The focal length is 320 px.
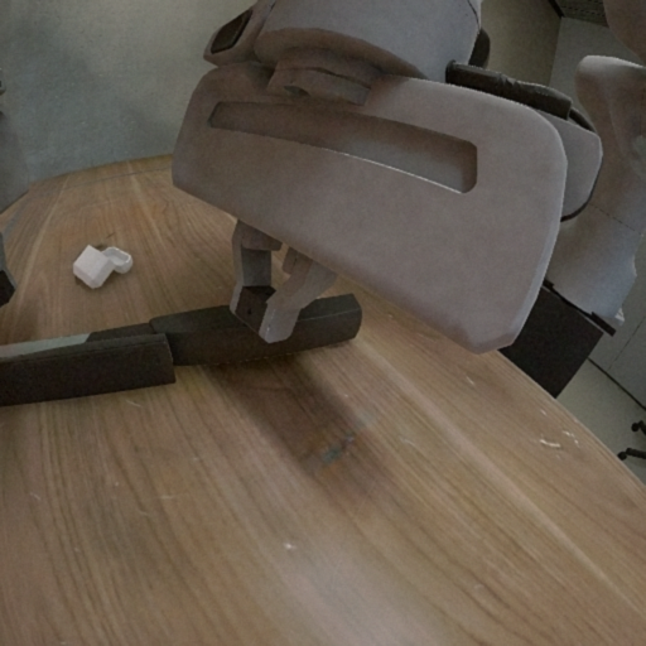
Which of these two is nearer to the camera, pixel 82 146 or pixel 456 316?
pixel 456 316

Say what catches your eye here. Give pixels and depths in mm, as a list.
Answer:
- white earbud case [92,259]: 255 mm

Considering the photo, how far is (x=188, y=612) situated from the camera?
93 mm

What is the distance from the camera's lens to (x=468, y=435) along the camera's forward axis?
0.19 meters

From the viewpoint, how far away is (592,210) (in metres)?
0.33

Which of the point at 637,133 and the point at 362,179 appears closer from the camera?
the point at 362,179

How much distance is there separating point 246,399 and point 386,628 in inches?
6.05

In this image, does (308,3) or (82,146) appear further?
(82,146)

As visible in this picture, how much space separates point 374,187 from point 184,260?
10.97 inches

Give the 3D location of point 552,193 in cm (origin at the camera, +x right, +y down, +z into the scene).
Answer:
(5.9, -3.3, 6.5)

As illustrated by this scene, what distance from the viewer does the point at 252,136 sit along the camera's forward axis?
0.12 metres

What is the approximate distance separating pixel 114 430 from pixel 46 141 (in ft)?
3.06

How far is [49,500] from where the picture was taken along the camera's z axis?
11.3 centimetres

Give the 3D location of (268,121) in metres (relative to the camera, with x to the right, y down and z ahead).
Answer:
(-0.024, -0.088, 0.122)

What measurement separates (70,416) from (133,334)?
0.232 ft

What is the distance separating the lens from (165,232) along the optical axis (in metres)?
0.37

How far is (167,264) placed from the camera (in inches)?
12.19

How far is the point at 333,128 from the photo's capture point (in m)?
0.10
